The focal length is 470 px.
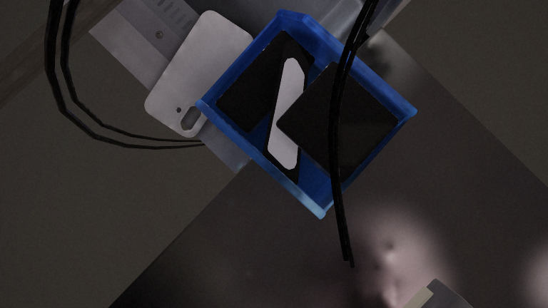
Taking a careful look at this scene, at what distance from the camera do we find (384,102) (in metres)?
0.50

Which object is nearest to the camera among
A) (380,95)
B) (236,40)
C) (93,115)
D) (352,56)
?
(352,56)

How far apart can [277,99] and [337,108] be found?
7.38 inches

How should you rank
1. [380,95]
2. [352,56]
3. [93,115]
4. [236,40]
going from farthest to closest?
[236,40] > [380,95] > [93,115] > [352,56]

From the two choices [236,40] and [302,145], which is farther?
[236,40]

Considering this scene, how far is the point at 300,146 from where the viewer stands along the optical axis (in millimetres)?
477

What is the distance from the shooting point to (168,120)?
58.4 centimetres

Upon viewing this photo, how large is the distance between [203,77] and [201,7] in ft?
0.30

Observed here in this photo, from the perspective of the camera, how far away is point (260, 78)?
53.3 centimetres

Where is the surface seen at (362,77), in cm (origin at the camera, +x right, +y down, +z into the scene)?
(9.0, -7.8, 48.2)

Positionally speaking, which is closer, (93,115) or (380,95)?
(93,115)

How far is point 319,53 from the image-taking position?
0.53m

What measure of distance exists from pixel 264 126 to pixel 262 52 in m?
0.10

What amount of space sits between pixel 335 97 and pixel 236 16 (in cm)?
31.8

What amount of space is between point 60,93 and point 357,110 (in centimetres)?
27.5

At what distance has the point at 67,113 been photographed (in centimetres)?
36.8

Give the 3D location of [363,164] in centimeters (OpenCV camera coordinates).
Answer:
(9.0, 1.0, 47.8)

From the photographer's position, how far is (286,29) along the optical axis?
55.1 centimetres

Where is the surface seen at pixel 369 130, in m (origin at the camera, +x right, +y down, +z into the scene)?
(0.095, -0.023, 0.474)

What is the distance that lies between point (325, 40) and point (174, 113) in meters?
0.22

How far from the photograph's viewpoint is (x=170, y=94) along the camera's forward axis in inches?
22.99

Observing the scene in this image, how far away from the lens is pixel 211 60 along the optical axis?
584mm

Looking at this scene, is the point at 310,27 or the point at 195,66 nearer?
the point at 310,27
